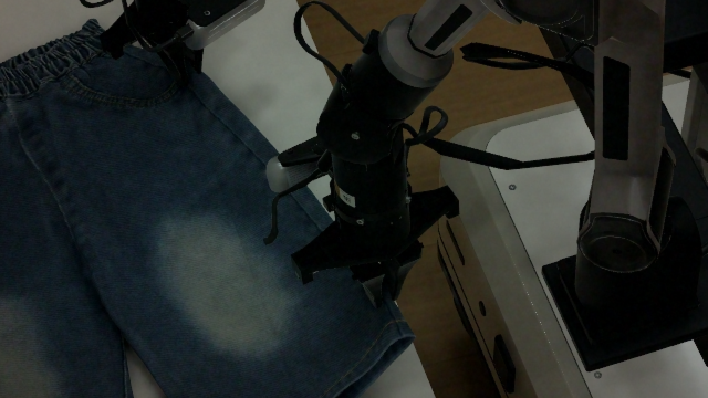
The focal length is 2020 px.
distance camera pixel (685,19)
Tell me briefly. -> Somewhere near 6.1 feet.
Pick the farther one: pixel (461,173) or pixel (134,107). Answer in a sentence. -> The farther one is pixel (461,173).
Say the depth of pixel (232,163). Tell me briefly. -> Estimated at 6.1 feet.
Pixel (685,19) is how far from pixel (73,6)? Tell me briefly. -> Looks like 2.0 feet.
At what distance from the camera does pixel (433,167) appear? Tell me briefly. -> 9.2 feet or so.
